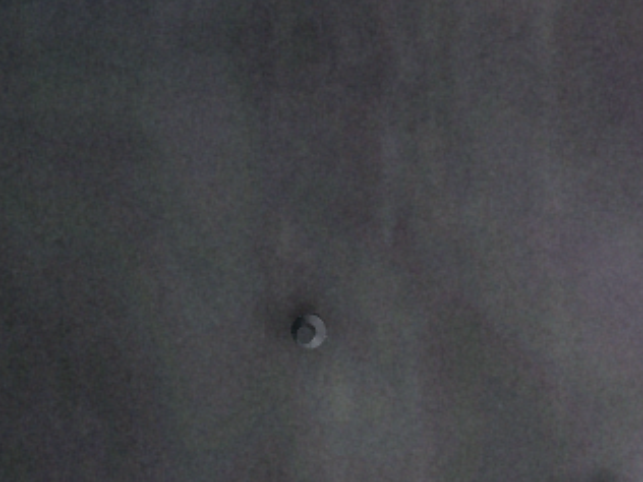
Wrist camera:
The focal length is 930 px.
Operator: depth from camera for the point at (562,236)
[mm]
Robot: I'd estimate 212 mm.
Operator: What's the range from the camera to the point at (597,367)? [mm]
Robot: Around 213 mm.
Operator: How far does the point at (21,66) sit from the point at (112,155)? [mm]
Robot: Around 28 mm, point to point.
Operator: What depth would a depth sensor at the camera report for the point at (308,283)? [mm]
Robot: 221 mm from the camera.
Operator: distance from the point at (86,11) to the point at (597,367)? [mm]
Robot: I get 143 mm.
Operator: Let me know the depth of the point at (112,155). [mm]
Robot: Maybe 225 mm.
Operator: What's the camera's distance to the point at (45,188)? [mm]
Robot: 227 mm, roughly.
